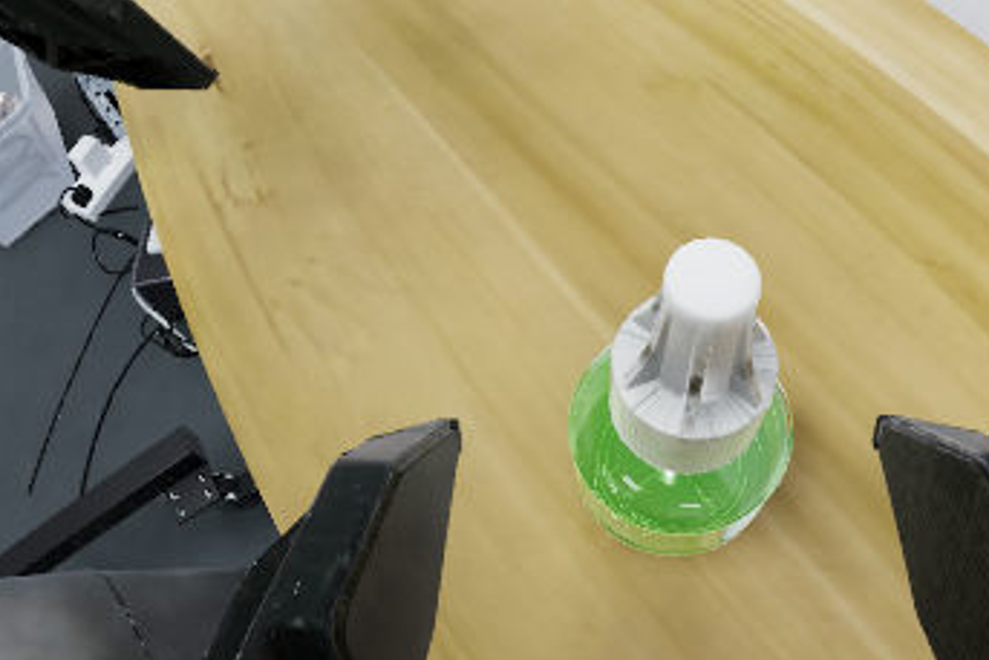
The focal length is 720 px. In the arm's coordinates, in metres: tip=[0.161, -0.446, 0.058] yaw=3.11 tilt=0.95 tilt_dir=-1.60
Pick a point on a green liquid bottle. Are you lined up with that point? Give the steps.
Green liquid bottle: at (635, 494)
Where the gripper would land if lowered vertically: (664, 476)
Gap right in the image ≈ -0.005 m
Gap up in the image ≈ -0.002 m
Image right, in the arm's axes = (cos(yaw), sin(yaw)) = (cos(3.11), sin(3.11)) = (-1.000, 0.032)
Image up, in the arm's axes = (-sin(yaw), cos(yaw)) = (-0.032, -1.000)
Move = gap right * image right + gap up * image up = -0.005 * (-1.000, 0.032) + (-0.002) * (-0.032, -1.000) = (0.005, 0.002) m
New position = tip + move = (0.161, -0.446) + (0.005, 0.002) = (0.166, -0.444) m
Length of the move = sqrt(0.005^2 + 0.002^2) = 0.005 m
Lined up (within 0.02 m)? 0.005 < 0.02, so yes
